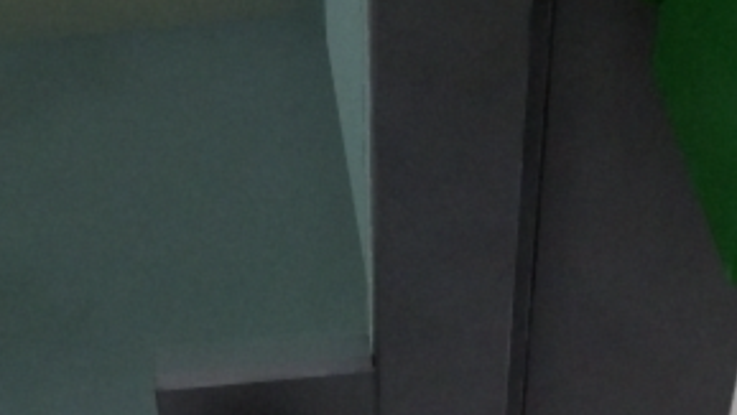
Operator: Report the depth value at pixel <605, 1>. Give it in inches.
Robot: 5.9 in
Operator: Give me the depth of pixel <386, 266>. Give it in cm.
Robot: 15.8 cm
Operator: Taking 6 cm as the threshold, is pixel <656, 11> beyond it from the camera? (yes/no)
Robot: yes
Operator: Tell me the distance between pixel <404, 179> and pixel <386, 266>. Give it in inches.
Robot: 0.4 in
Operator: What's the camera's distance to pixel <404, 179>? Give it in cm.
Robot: 15.1 cm
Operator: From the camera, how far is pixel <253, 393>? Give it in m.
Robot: 0.167 m
